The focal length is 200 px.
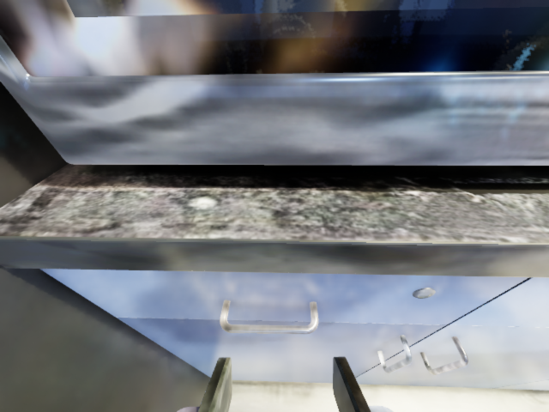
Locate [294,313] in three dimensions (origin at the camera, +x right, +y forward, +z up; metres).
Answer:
(0.026, 0.259, -0.140)

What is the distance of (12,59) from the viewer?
0.125 metres

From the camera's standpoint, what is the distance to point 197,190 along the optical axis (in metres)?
0.183

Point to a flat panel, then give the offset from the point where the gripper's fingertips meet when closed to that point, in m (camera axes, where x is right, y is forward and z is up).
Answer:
(539, 386), offset (0.832, 0.511, -0.475)

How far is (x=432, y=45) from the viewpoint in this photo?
0.381ft

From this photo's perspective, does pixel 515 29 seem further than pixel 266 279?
No

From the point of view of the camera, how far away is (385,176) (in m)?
0.194

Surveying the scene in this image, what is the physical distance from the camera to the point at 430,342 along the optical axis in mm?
333

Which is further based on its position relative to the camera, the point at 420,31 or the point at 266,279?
the point at 266,279

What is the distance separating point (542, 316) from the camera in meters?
0.244

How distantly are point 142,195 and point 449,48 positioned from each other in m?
0.243

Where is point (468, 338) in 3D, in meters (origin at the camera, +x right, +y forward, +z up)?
(0.304, 0.312, -0.208)

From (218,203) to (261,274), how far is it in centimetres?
7.9

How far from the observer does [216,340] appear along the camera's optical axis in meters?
0.357

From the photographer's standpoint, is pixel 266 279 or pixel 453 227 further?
pixel 266 279

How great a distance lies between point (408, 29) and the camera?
4.40 inches

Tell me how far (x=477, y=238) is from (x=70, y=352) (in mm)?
414

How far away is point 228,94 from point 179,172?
0.352ft
